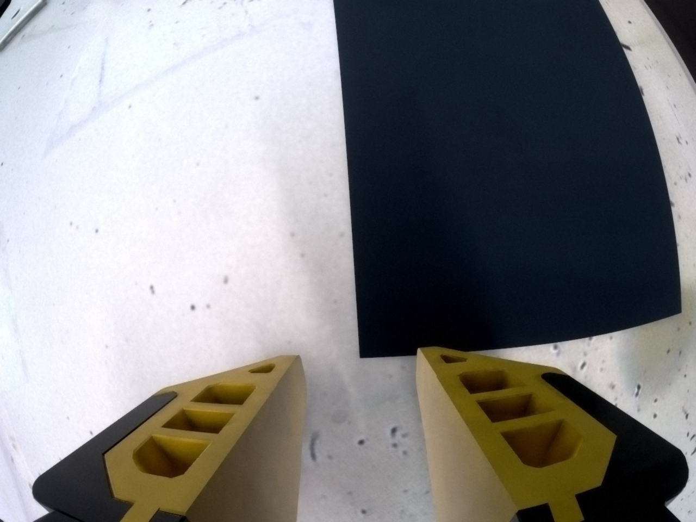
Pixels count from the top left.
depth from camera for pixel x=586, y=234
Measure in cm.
Approximately 12.6 centimetres.

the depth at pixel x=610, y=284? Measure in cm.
Its depth is about 12.4 centimetres.

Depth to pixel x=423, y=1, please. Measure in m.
Pixel x=423, y=1 sits about 0.138 metres away.

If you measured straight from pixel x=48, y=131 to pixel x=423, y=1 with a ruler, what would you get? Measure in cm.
I get 22.5 centimetres.

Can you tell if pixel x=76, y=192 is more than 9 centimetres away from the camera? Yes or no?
yes

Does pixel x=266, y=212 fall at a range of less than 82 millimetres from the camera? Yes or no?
no

